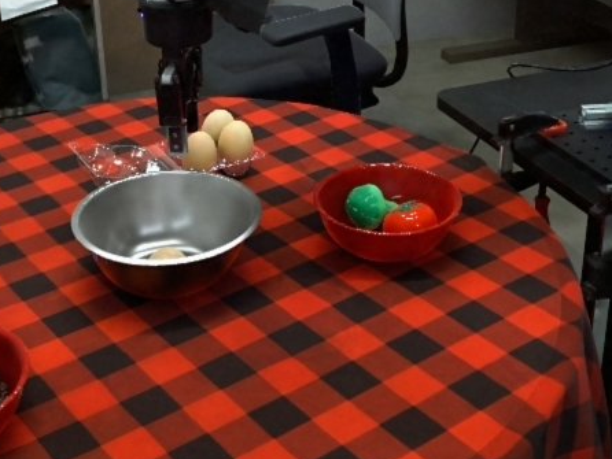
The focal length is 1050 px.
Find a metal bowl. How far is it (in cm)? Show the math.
Position in the image: (118, 236)
Opposite edges: (74, 234), (250, 234)
Size in the image = 250 − 74 = 176 px
Real size ≈ 17.8 cm
Distance = focal length × real size / size in the image = 1050 × 17.8 / 176 = 106.2 cm
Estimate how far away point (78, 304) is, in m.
1.076
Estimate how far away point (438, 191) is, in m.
1.186
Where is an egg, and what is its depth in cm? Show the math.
Position in the image: (240, 137)
Opposite edges: (236, 120), (236, 161)
Size in the image = 161 − 120 = 41 px
Real size ≈ 5.1 cm
Distance = focal length × real size / size in the image = 1050 × 5.1 / 41 = 130.6 cm
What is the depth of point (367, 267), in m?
1.121
